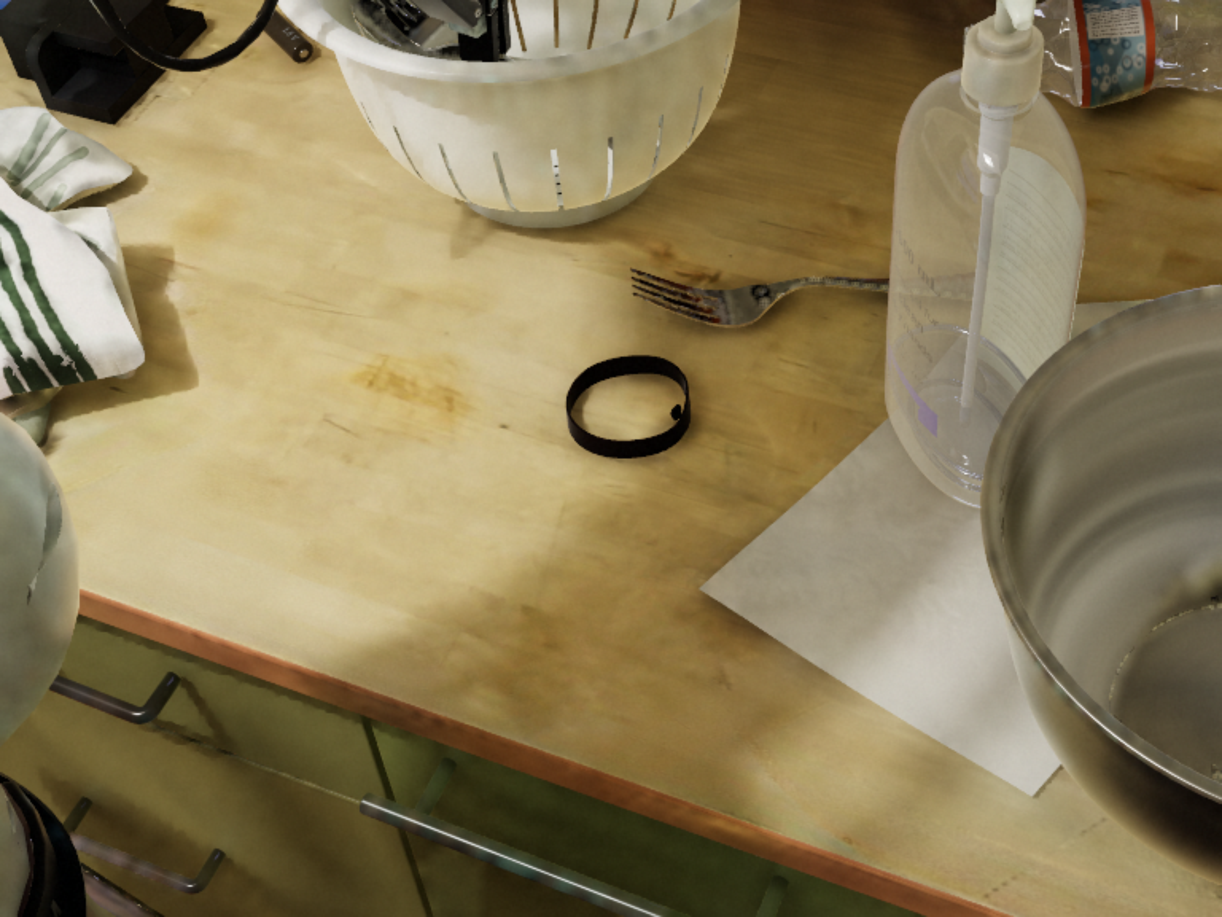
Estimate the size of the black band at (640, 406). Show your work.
Actual span ≈ 6.3 cm
Endpoints: (566, 406), (690, 406)
Span in the image = 690 - 566 = 124 px
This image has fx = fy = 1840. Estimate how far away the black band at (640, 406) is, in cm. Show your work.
Depth = focal length × actual span / span in the image = 1840 × 6.3 / 124 = 93.5 cm
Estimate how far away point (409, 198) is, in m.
1.03
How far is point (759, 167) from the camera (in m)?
1.02
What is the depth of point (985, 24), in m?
0.71
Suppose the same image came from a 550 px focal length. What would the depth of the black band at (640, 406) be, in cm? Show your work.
Depth = focal length × actual span / span in the image = 550 × 6.3 / 124 = 27.9 cm
